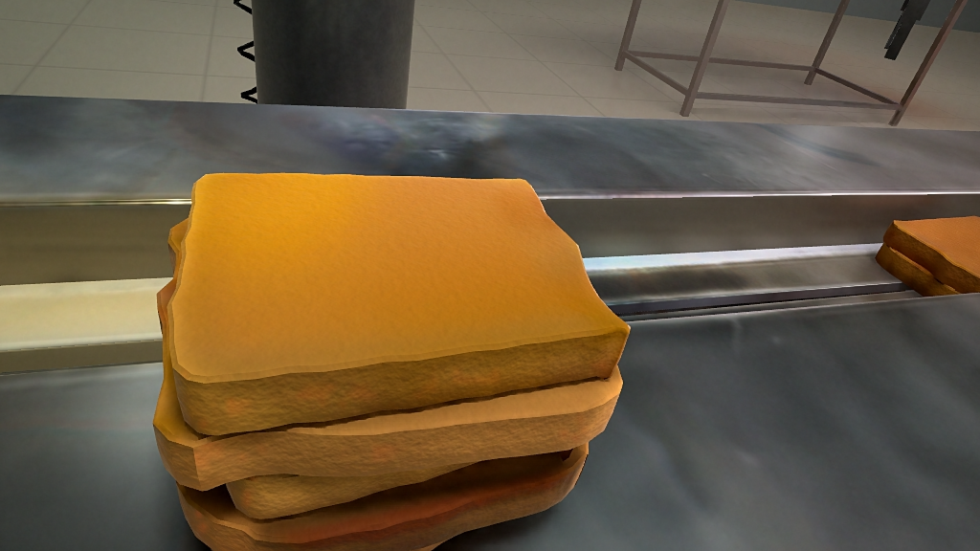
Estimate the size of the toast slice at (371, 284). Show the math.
Real span: about 8.0 cm
Endpoints: (167, 310), (582, 258)
Span in pixels = sqrt((582 - 167)^2 + (310 - 258)^2) = 418 px
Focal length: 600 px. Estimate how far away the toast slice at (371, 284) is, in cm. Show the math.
Depth = focal length * real span / span in pixels = 600 * 8.0 / 418 = 11.5 cm
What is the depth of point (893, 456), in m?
0.191
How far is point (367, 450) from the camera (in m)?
0.103
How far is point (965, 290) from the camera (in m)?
0.335
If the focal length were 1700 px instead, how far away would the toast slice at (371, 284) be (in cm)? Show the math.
Depth = focal length * real span / span in pixels = 1700 * 8.0 / 418 = 32.5 cm
